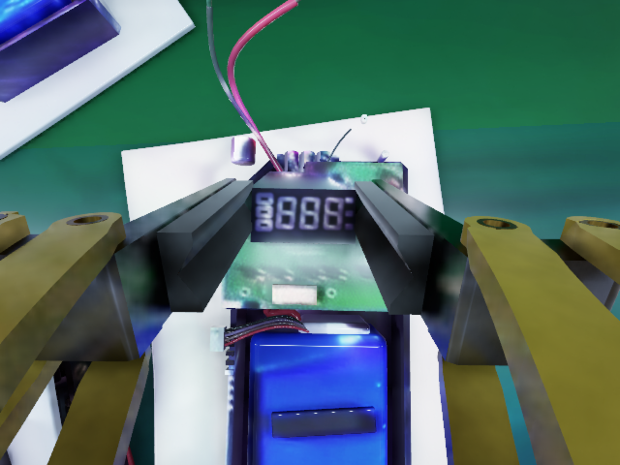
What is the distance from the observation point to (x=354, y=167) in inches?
5.25

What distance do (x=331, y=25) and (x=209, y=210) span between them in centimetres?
19.7

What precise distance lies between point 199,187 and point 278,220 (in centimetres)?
9.6

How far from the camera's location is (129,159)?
0.19 metres

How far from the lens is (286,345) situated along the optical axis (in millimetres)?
152

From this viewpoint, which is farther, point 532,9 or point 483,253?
point 532,9

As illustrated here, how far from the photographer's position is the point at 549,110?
19.9cm

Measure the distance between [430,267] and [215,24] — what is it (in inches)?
9.21

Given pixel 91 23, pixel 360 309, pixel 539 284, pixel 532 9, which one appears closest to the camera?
pixel 539 284

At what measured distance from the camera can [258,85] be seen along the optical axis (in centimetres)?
20.2

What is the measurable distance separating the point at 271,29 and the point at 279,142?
8.6cm

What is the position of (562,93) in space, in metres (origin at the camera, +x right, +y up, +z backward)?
(0.177, 0.098, -0.200)

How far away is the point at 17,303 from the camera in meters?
0.03

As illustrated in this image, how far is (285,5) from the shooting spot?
0.10 meters

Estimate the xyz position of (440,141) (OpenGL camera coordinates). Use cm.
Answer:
(9.1, 6.3, -19.8)

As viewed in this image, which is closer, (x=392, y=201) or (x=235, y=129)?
(x=392, y=201)

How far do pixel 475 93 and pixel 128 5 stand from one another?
25.3cm

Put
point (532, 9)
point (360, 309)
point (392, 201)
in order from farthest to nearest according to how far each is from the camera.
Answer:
point (532, 9)
point (360, 309)
point (392, 201)

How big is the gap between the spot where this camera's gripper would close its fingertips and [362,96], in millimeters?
117

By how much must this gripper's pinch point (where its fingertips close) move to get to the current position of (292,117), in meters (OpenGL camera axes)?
(-0.010, 0.067, -0.072)

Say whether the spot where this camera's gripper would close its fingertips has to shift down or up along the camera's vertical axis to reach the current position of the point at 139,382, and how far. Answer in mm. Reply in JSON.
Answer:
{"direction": "down", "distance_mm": 41}

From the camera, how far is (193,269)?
7.0 cm

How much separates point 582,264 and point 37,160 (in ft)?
0.94

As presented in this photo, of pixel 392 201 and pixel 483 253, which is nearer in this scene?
pixel 483 253

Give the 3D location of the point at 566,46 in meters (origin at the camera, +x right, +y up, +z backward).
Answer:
(0.183, 0.132, -0.202)

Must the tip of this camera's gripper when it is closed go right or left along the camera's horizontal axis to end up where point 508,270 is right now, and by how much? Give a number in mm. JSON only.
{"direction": "right", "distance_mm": 26}

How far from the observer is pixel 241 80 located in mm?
202
